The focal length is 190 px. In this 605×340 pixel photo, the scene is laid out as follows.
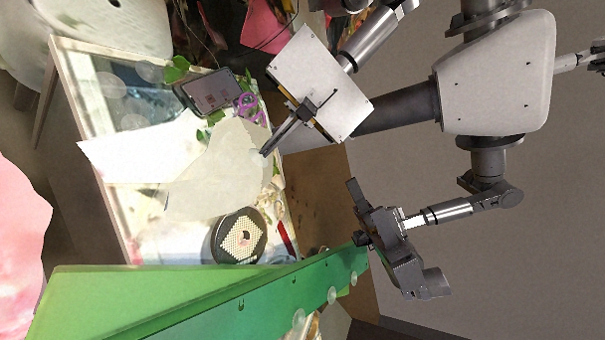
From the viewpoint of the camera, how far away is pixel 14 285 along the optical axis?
27.7 cm

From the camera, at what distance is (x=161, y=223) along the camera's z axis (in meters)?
0.344

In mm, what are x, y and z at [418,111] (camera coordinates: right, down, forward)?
(395, -201, 673)

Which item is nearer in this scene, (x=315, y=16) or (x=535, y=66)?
(x=535, y=66)

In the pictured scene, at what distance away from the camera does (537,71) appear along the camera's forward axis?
492mm

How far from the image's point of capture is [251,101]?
0.558m

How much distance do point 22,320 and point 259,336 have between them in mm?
351

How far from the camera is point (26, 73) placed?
1.608ft

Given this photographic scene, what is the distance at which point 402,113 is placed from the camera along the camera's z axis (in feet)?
2.282

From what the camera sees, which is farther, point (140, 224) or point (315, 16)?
point (315, 16)

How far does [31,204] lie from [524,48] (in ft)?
3.422

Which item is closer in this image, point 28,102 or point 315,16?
point 28,102

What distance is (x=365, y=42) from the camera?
0.944ft

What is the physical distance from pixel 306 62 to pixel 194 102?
271mm

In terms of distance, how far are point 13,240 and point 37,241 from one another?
0.89 inches

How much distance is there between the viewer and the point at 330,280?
550mm

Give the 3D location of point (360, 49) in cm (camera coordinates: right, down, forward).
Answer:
(8.5, -18.0, 28.9)

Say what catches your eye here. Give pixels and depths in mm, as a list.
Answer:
- pale grey sheet (233, 168): 413 mm
- green bar (103, 293): 247 mm
- suction cup (109, 87): 301 mm
- long dark green board (236, 330): 329 mm
- dark patterned spool (238, 233): 443 mm
- phone (201, 91): 429 mm
